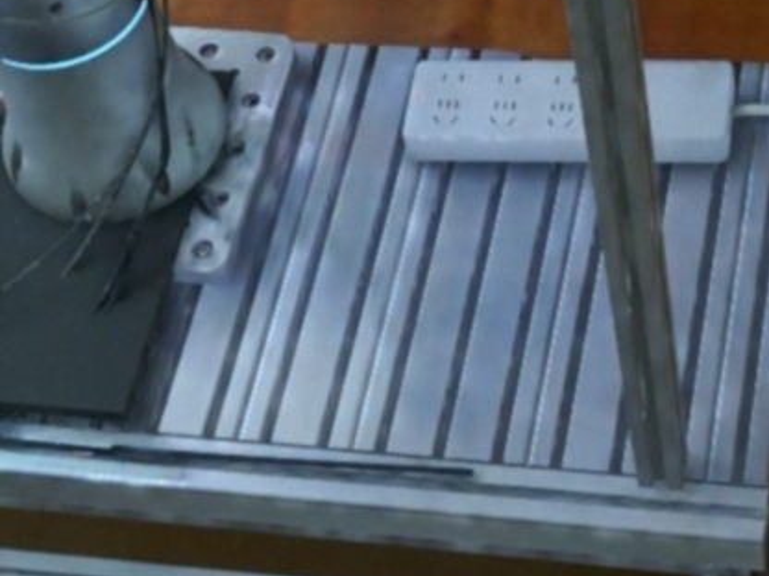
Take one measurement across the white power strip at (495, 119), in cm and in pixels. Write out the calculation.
Real size ~ 7.7 cm
Endpoints: (495, 60), (495, 160)
Size in the image = 160 - 60 = 100 px
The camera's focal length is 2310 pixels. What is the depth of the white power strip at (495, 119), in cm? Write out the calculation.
Distance = focal length * real size / size in the image = 2310 * 7.7 / 100 = 177.9 cm
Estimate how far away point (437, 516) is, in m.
1.52
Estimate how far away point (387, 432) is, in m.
1.57
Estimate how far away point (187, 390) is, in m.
1.59
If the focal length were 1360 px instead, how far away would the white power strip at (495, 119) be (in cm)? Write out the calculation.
Distance = focal length * real size / size in the image = 1360 * 7.7 / 100 = 104.7 cm
